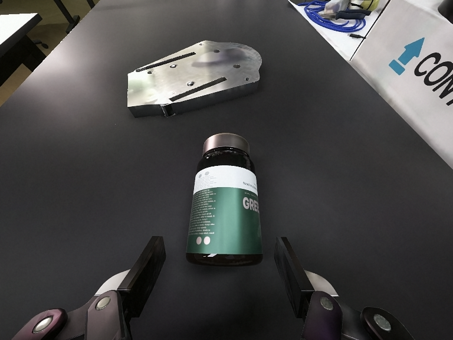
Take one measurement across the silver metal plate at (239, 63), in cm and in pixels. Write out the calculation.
True span ≈ 26.3 cm
Opposite edges: (127, 96), (261, 57)
Apparent span = √((261 − 127)² + (96 − 57)²) = 140 px
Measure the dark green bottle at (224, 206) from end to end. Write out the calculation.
True span ≈ 9.8 cm
Opposite edges: (224, 147), (224, 266)
Apparent span = 266 − 147 = 119 px
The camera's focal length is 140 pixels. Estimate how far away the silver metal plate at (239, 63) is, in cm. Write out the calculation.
Distance = focal length × true span ÷ apparent span = 140 × 26.3 ÷ 140 = 26.3 cm
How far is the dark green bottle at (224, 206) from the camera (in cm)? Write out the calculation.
Distance = focal length × true span ÷ apparent span = 140 × 9.8 ÷ 119 = 11.5 cm
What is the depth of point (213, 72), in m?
0.269
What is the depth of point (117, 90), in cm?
27.9
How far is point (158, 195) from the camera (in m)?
0.180
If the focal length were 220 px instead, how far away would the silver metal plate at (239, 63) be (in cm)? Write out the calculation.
Distance = focal length × true span ÷ apparent span = 220 × 26.3 ÷ 140 = 41.3 cm
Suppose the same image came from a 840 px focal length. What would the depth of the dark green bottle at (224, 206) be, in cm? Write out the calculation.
Distance = focal length × true span ÷ apparent span = 840 × 9.8 ÷ 119 = 69.2 cm
